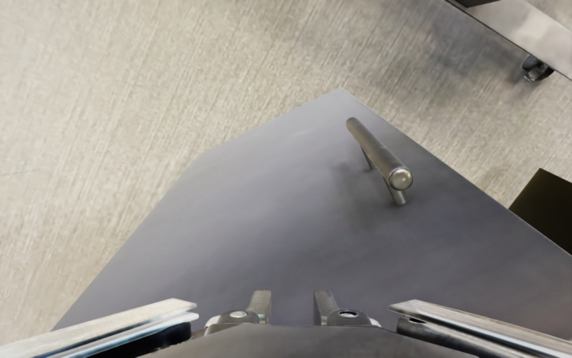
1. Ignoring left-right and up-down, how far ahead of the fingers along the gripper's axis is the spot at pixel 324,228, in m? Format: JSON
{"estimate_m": 0.098}
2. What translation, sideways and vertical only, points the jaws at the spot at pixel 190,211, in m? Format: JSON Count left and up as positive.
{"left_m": 0.104, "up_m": 0.026}
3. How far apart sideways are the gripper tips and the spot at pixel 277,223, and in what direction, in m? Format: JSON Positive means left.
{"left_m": 0.009}
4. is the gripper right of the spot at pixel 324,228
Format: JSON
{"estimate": false}
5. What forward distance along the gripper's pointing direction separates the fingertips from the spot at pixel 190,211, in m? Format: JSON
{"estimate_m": 0.288}
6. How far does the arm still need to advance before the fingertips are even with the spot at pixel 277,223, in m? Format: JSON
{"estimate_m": 0.142}
